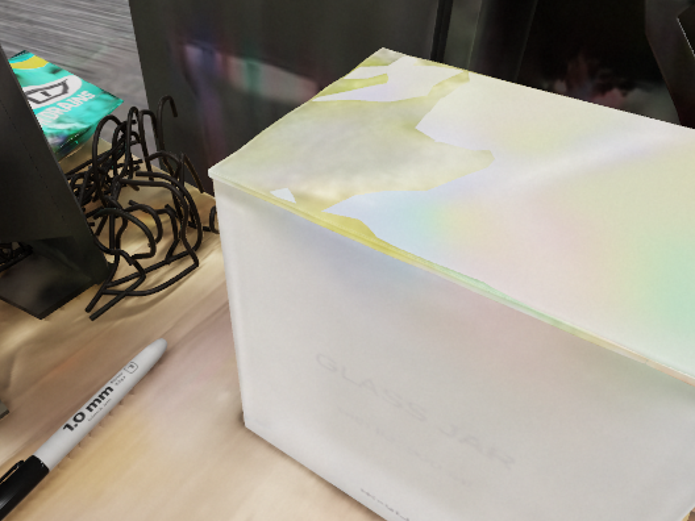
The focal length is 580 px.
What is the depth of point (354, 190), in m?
0.177
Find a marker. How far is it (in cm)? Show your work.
Position in the image: (62, 437)
Edges: (42, 461), (165, 339)
Size in pixels = √((165 − 42)² + (461 − 339)²) = 173 px
Physical size ≈ 8.3 cm
Distance from the camera = focal length × physical size / size in pixels = 580 × 8.3 / 173 = 27.8 cm
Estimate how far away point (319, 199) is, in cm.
17.4
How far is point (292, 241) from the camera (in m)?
0.182
